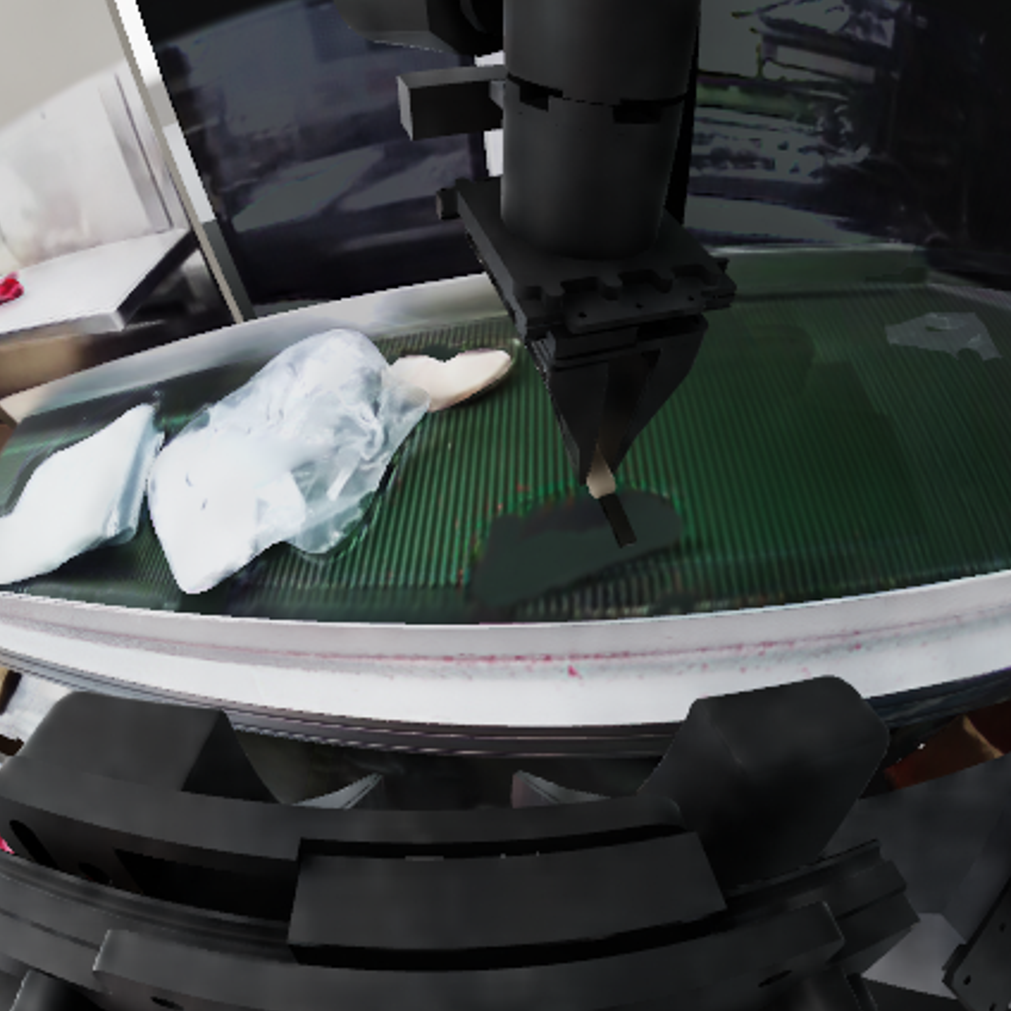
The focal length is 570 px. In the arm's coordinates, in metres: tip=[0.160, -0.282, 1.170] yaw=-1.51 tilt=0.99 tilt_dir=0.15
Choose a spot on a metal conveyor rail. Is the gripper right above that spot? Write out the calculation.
Metal conveyor rail: at (664, 685)
Spot straight below the gripper: (515, 830)
Error right in the picture ≈ 0.094 m
Error up in the picture ≈ 0.050 m
Picture right, in the arm's axes = (cos(yaw), sin(yaw)) = (cos(-1.51), sin(-1.51)) = (0.061, -0.998)
Picture up, in the arm's axes = (-sin(yaw), cos(yaw)) = (0.998, 0.061)
Move = error right × picture right + error up × picture up = 0.094 × (0.061, -0.998) + 0.050 × (0.998, 0.061) = (0.056, -0.091) m
Goal = tip + move = (0.160, -0.282) + (0.056, -0.091) = (0.216, -0.373) m
Length of the move = √(0.056² + (-0.091)²) = 0.107 m
Lined up (within 0.02 m)? 0.107 ≥ 0.02, so no
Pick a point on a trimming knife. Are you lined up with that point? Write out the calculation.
Trimming knife: at (602, 487)
Spot straight below the gripper: (515, 830)
Error right in the picture ≈ 0.063 m
Error up in the picture ≈ 0.116 m
Picture right, in the arm's axes = (cos(yaw), sin(yaw)) = (cos(-1.51), sin(-1.51)) = (0.061, -0.998)
Picture up, in the arm's axes = (-sin(yaw), cos(yaw)) = (0.998, 0.061)
Move = error right × picture right + error up × picture up = 0.063 × (0.061, -0.998) + 0.116 × (0.998, 0.061) = (0.120, -0.056) m
Goal = tip + move = (0.160, -0.282) + (0.120, -0.056) = (0.280, -0.338) m
Length of the move = √(0.120² + (-0.056)²) = 0.132 m
Lined up (within 0.02 m)? 0.132 ≥ 0.02, so no
